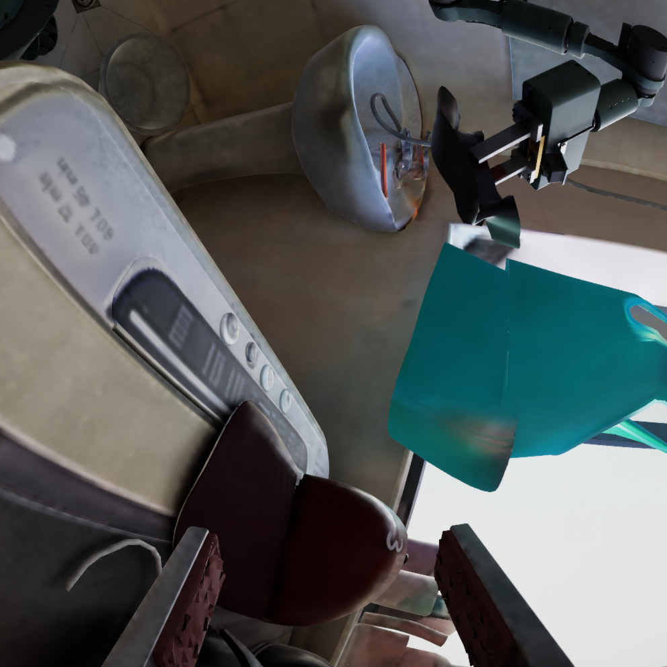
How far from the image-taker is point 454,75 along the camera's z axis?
2.438 ft

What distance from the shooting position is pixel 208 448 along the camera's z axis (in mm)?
185

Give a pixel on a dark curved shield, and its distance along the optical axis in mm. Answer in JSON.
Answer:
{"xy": [456, 157], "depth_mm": 255}

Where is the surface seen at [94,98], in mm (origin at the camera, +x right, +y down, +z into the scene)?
(-99, -98, 99)

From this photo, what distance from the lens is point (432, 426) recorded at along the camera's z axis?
366 mm

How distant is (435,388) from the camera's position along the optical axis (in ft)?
1.18

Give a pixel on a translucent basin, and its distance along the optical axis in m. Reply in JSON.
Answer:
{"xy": [137, 80], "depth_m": 0.785}

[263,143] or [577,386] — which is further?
[263,143]

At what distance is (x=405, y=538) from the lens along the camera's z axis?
23.1cm

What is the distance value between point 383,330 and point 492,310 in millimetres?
203

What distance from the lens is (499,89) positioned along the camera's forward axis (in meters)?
0.73

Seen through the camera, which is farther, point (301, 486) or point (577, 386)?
point (577, 386)

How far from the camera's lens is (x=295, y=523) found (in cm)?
20.6

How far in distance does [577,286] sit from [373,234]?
45.9 centimetres

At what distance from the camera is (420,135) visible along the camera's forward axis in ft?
3.01

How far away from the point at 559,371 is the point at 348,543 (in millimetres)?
291

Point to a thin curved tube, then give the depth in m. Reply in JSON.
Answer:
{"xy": [129, 541], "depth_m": 0.115}

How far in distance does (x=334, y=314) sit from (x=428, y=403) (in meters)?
0.30

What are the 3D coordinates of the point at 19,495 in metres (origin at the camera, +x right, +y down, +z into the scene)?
(-0.106, 0.057, 0.076)

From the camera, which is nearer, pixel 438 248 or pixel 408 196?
pixel 438 248

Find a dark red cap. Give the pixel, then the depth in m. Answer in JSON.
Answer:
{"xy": [339, 536], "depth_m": 0.201}
